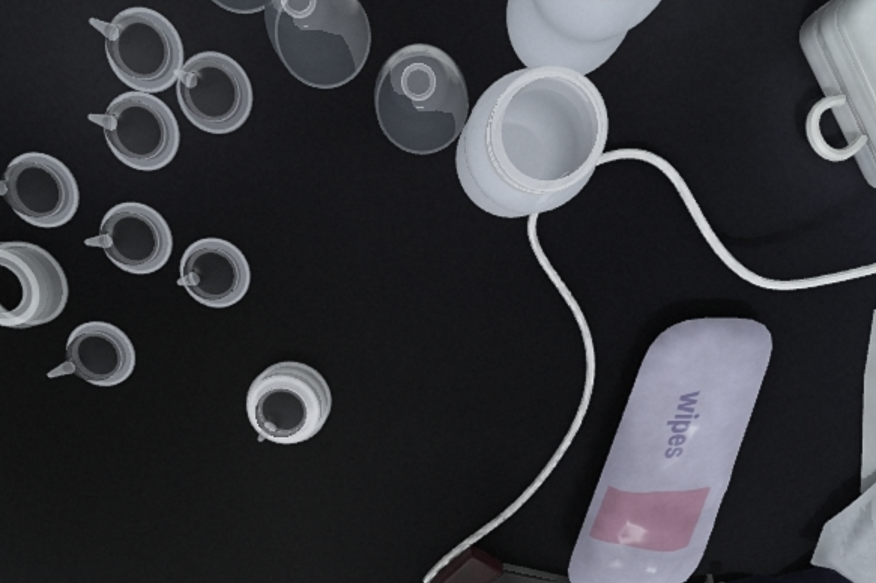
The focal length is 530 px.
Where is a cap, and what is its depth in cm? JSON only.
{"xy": [308, 20], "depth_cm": 20.7}
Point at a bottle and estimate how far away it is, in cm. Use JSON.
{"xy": [520, 163], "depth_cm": 26.2}
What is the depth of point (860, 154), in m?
0.256
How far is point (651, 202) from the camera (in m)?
0.268
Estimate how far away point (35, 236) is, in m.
0.272
